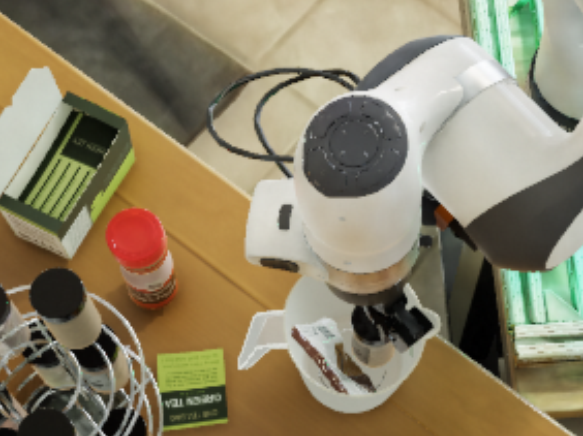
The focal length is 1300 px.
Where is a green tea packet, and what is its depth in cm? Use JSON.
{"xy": [178, 372], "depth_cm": 128.0}
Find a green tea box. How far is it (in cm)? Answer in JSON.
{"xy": [56, 191], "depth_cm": 129.5}
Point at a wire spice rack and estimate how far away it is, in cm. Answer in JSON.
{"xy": [83, 399], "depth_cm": 126.2}
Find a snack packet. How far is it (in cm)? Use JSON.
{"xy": [338, 362], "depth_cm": 126.4}
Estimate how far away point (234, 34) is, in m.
2.452
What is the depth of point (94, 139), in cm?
131.5
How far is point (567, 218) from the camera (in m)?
0.854
